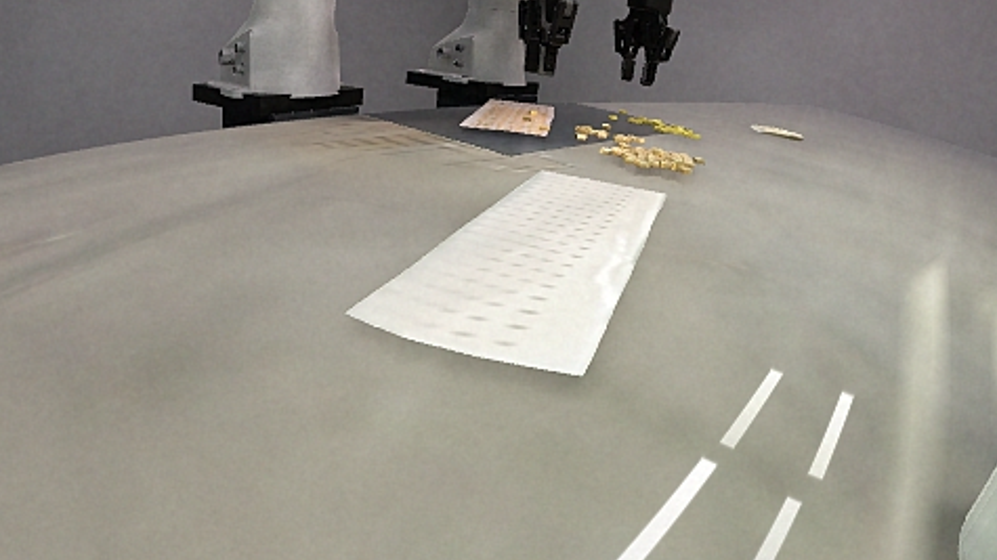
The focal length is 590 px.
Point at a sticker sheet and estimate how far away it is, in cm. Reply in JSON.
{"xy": [494, 124], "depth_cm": 68.7}
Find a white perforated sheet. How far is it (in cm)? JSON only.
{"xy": [523, 252], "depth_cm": 30.7}
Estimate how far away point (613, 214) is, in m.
0.39
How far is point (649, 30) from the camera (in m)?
0.90
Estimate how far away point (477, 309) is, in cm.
24.1
